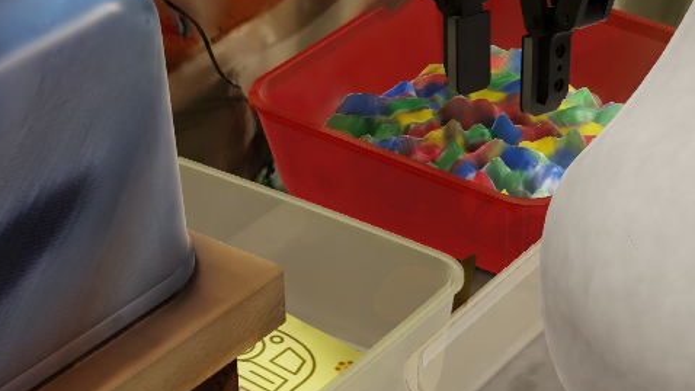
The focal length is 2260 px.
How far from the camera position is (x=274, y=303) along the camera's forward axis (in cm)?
70.3

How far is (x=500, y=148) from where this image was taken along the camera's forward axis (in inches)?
47.42

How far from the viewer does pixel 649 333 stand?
496mm

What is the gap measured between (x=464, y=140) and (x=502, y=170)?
46 mm

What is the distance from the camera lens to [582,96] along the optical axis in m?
1.283

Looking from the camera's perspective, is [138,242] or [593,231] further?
[138,242]

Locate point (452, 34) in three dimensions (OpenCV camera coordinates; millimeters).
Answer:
(49, -75, 1046)

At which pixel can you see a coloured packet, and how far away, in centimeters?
(409, 112), 125.1 centimeters

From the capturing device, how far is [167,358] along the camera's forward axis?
0.667 meters

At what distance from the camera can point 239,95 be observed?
1.208 meters

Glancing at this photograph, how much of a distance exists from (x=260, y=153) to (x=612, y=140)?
73.6cm

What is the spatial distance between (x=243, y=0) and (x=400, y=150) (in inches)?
4.61

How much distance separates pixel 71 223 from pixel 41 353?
4.0 centimetres

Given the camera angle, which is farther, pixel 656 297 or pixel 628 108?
pixel 628 108

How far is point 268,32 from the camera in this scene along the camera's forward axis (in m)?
1.231

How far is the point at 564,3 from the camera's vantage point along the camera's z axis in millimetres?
989

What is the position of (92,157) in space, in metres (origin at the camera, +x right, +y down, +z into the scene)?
(-0.071, -0.011, 0.632)
